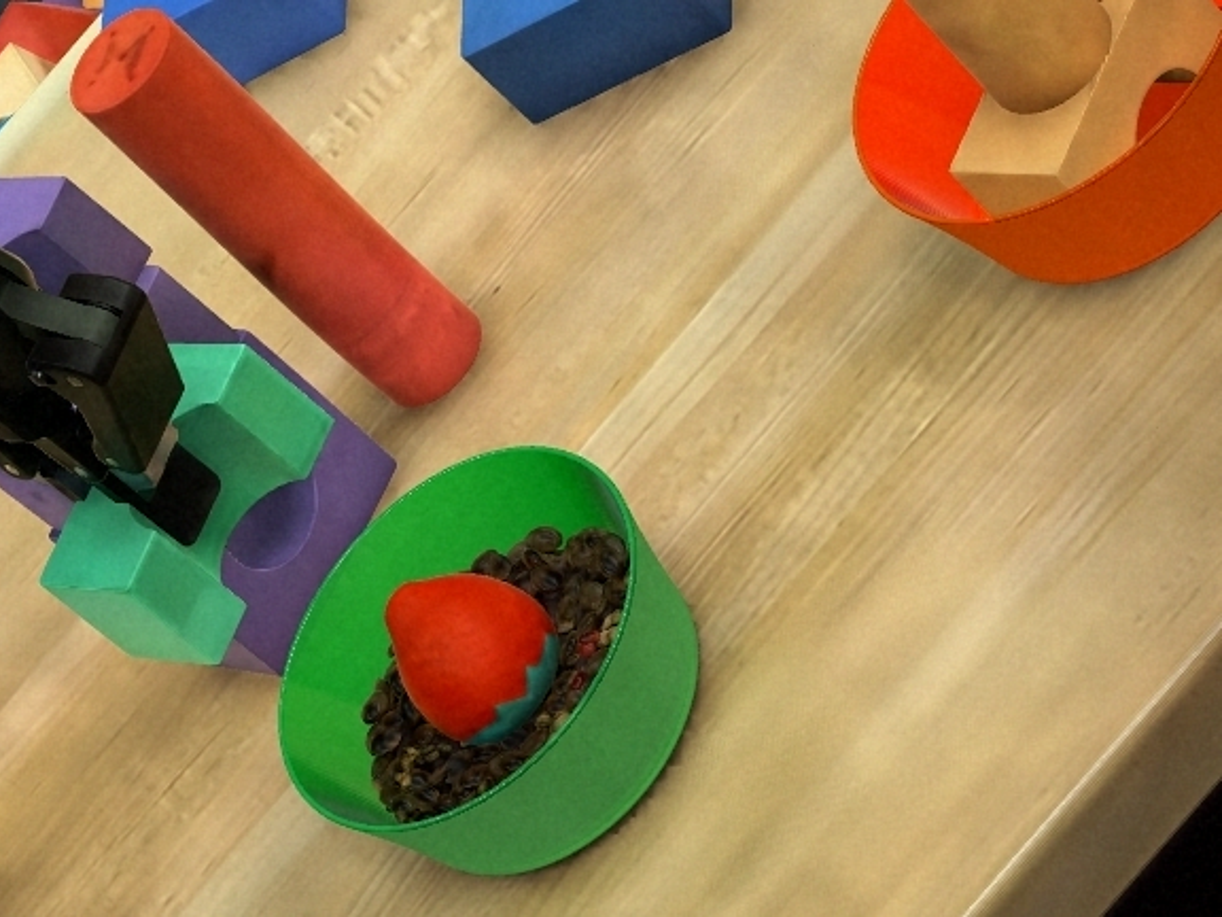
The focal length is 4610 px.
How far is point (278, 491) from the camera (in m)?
1.371
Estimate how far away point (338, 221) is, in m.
1.342
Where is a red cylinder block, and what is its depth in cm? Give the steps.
Location: (236, 164)
Edge pixels: (233, 256), (320, 164)
Span in the image = sqrt((320 - 233)^2 + (256 - 164)^2) = 127 px
True span: about 3.7 cm
Distance from the camera = focal length * true span / span in the image = 4610 * 3.7 / 127 = 134.3 cm
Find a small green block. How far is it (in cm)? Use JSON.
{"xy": [196, 625], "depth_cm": 119.4}
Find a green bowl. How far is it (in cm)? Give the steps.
Location: (656, 705)
Edge pixels: (424, 855), (575, 454)
Span in the image = sqrt((575 - 424)^2 + (855 - 454)^2) = 428 px
True span: about 11.8 cm
Distance from the camera = focal length * true span / span in the image = 4610 * 11.8 / 428 = 127.1 cm
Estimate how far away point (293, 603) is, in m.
1.358
